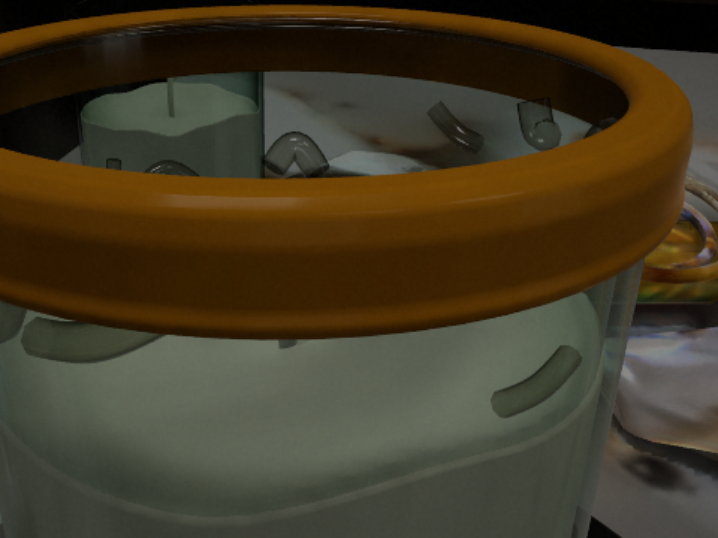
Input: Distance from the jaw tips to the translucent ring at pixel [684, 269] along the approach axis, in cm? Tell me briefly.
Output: Around 20.7 cm forward.
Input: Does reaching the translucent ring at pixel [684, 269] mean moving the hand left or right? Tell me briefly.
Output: Going by the photo, right.
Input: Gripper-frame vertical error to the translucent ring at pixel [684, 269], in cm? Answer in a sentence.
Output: Move the gripper 6.0 cm down.
